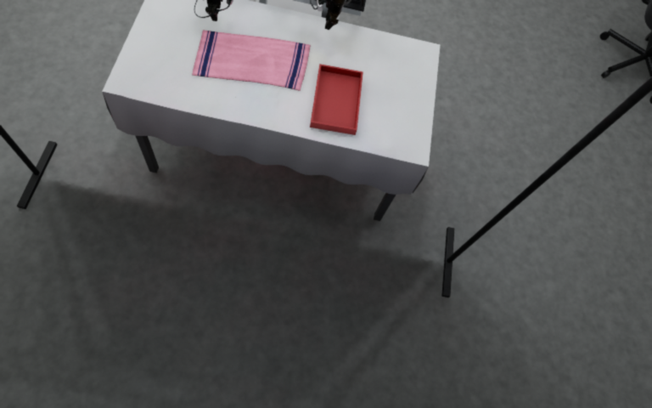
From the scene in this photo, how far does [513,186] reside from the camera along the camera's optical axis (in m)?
2.97

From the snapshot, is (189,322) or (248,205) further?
(248,205)

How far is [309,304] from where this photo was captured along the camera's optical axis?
8.241ft

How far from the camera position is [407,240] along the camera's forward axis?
8.960 feet

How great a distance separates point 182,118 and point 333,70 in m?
0.68

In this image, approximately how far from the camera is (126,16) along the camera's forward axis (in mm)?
3121

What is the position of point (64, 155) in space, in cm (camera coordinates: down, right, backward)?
(-26.5, -141.7, -267.6)

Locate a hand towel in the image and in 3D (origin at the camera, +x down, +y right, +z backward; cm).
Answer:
(228, 65), at (-60.0, -42.3, -214.5)

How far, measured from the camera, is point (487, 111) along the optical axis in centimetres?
318.3

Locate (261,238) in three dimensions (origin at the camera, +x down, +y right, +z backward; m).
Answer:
(0.183, -0.346, -2.625)

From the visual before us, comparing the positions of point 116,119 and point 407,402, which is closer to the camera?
point 116,119

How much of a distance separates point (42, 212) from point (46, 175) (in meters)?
0.22

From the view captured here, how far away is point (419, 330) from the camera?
8.307 ft

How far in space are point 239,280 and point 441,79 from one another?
73.05 inches

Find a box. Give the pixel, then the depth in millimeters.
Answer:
(328,110), 2115 millimeters

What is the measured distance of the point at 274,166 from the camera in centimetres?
281.6

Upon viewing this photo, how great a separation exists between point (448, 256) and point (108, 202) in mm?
1844

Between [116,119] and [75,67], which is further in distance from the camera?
[75,67]

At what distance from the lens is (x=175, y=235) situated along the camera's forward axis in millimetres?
2572
